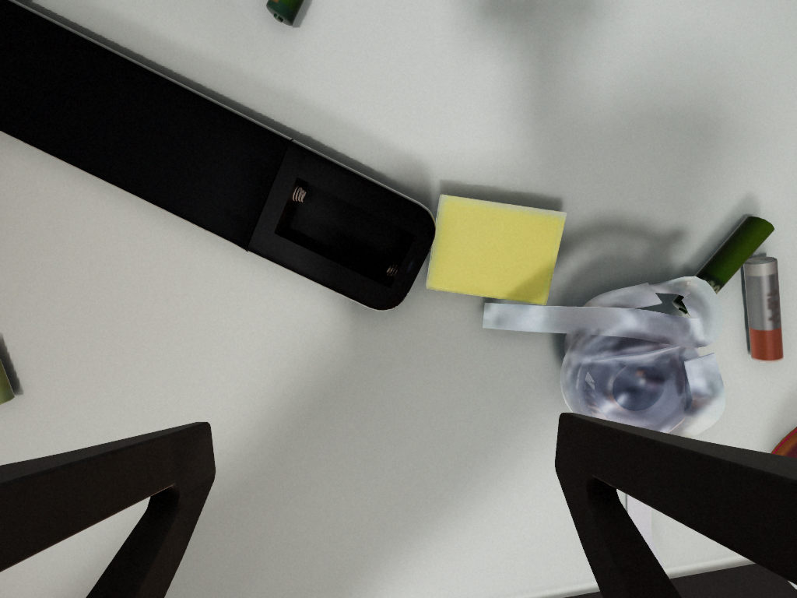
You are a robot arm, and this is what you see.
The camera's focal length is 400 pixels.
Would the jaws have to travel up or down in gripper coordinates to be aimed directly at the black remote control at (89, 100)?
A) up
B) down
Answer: A)
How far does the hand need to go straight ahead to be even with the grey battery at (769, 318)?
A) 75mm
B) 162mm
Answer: A)
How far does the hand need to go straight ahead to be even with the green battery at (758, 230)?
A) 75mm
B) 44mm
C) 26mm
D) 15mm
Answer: A)
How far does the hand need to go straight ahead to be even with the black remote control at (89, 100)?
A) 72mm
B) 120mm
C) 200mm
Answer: A)
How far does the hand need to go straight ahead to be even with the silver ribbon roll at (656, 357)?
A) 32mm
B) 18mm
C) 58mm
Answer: C)
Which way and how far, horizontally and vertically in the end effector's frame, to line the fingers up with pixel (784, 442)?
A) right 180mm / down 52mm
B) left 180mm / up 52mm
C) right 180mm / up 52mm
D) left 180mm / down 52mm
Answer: A)
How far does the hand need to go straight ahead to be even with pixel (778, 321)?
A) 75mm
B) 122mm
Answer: A)
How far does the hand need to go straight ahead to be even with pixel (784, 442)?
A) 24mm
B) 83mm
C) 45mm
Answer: B)
